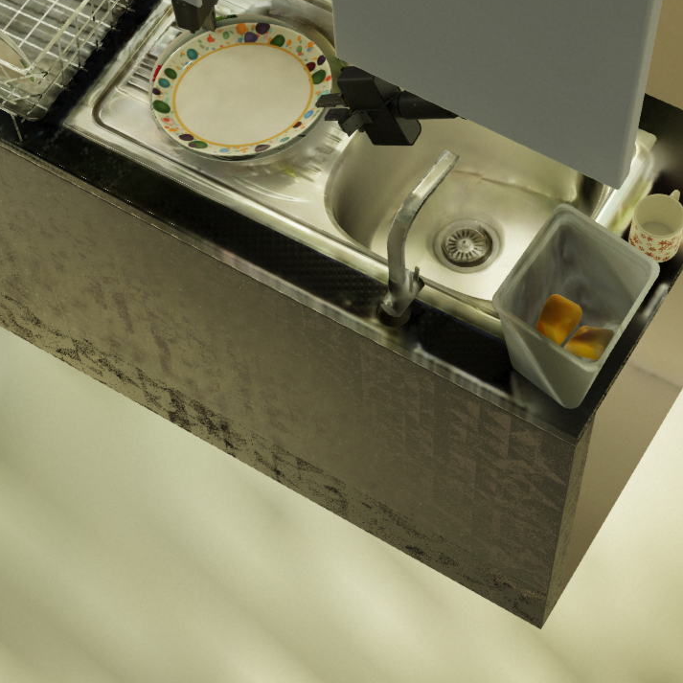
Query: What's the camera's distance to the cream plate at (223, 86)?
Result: ~2.9 meters
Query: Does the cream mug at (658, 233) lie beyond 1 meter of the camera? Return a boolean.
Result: true
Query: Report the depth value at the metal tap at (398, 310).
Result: ~2.7 meters
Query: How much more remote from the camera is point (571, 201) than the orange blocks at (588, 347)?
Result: ~0.4 meters
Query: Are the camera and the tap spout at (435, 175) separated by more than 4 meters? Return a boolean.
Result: false
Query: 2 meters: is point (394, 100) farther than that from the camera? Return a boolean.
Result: true
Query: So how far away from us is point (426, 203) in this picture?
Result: ~3.0 meters
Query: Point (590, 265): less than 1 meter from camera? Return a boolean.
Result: false
